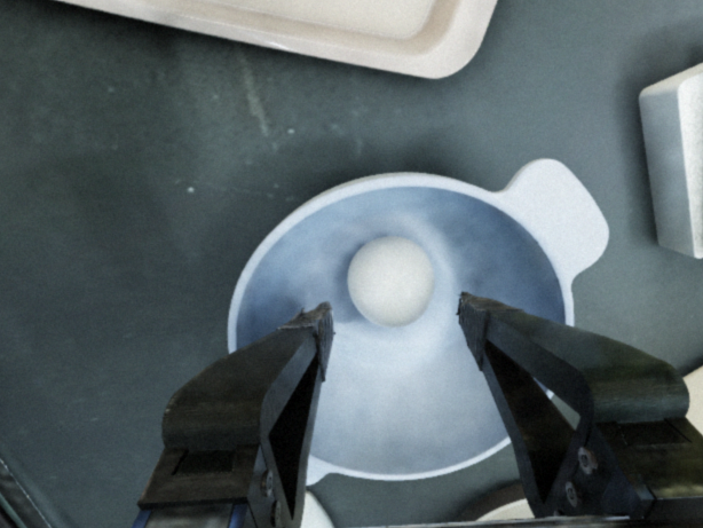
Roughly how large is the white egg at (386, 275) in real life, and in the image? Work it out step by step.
Physical size ≈ 3.9 cm
Opposite edges: (360, 249), (424, 313)
Size in the image = √((424 - 360)² + (313 - 249)²) = 91 px
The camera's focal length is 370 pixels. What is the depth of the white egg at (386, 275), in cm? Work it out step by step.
Distance from the camera = focal length · physical size / size in the image = 370 · 3.9 / 91 = 15.9 cm
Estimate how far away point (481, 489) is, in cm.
22.9
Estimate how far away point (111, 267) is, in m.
0.171
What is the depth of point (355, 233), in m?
0.164
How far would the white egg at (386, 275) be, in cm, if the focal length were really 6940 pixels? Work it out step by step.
Distance from the camera = focal length · physical size / size in the image = 6940 · 3.9 / 91 = 297.4 cm
